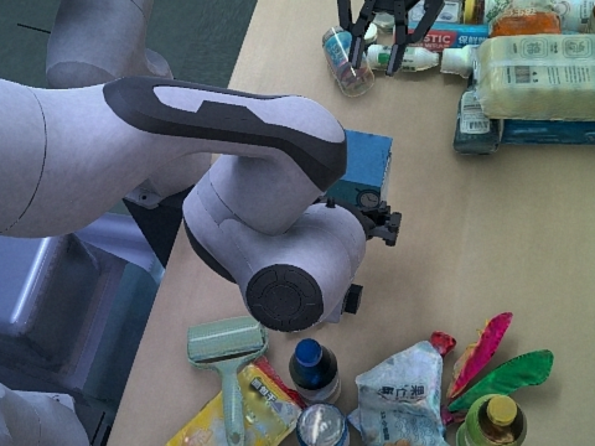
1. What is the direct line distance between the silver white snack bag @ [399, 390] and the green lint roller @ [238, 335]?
230 millimeters
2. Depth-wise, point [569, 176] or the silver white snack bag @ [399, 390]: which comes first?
The silver white snack bag @ [399, 390]
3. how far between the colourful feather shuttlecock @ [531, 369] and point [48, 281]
707 millimeters
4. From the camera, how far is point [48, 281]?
1164 millimeters
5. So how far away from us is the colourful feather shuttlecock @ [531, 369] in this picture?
990 millimeters
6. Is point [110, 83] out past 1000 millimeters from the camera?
No
